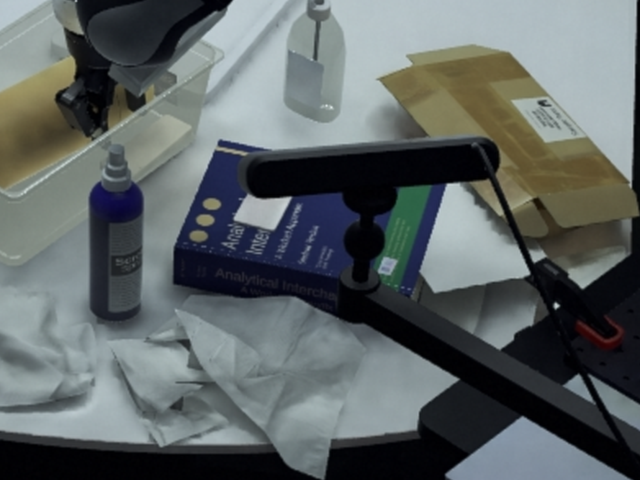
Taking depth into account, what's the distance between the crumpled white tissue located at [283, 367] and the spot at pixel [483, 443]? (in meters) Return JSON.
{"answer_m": 0.32}
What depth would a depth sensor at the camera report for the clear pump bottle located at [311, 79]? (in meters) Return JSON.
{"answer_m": 2.86}
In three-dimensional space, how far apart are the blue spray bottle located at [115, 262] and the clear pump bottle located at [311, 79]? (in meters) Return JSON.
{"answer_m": 0.38}
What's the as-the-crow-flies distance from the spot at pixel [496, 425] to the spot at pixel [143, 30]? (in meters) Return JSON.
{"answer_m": 0.48}
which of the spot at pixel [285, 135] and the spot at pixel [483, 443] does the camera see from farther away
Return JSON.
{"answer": "spot at pixel [285, 135]"}
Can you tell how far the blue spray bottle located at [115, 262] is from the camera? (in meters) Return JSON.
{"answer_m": 2.59}
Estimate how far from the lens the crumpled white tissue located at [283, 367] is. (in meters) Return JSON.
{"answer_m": 2.60}
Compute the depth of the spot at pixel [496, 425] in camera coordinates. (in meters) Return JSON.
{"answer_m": 2.36}
